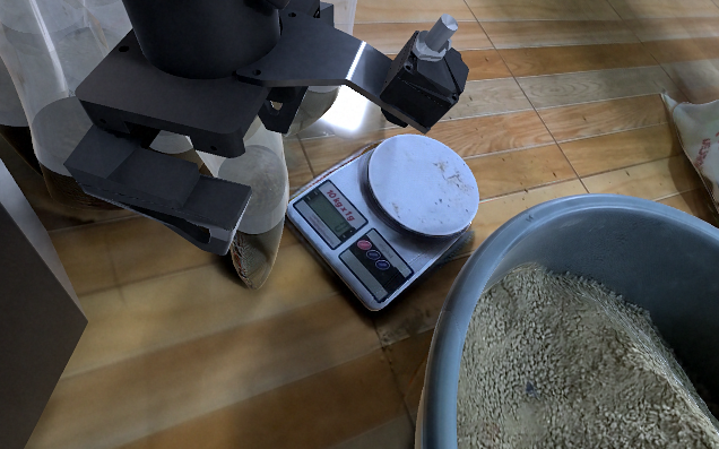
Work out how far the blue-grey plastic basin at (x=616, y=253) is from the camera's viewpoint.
17.7 inches

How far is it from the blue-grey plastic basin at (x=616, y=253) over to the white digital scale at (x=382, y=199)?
9.4 inches

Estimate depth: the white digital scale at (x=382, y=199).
19.2 inches

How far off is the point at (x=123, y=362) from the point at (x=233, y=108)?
12.1 inches

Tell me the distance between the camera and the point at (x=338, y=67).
7.0 inches

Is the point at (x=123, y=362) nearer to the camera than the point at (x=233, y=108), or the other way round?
the point at (x=233, y=108)

